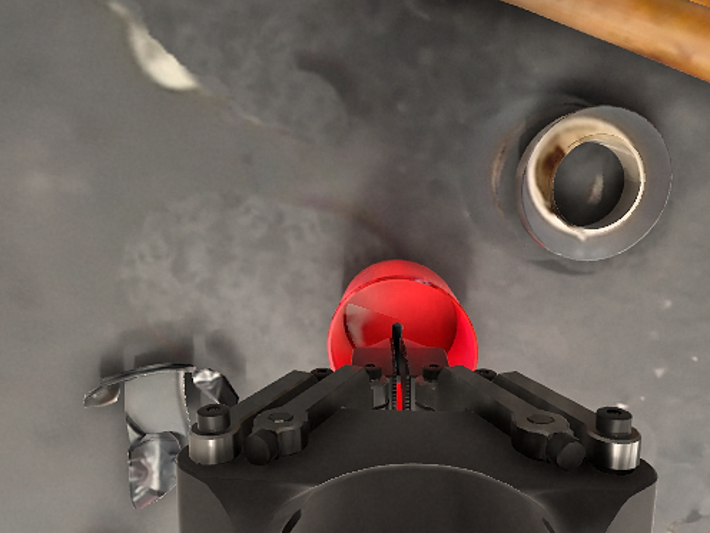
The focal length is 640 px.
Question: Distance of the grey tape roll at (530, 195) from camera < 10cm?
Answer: no

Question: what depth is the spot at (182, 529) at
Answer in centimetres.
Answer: 12.3cm

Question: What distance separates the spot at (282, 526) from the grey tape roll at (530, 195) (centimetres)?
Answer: 18.3cm

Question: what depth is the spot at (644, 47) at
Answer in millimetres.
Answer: 243mm

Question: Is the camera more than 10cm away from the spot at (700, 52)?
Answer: yes

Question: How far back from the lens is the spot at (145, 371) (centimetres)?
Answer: 27.1cm

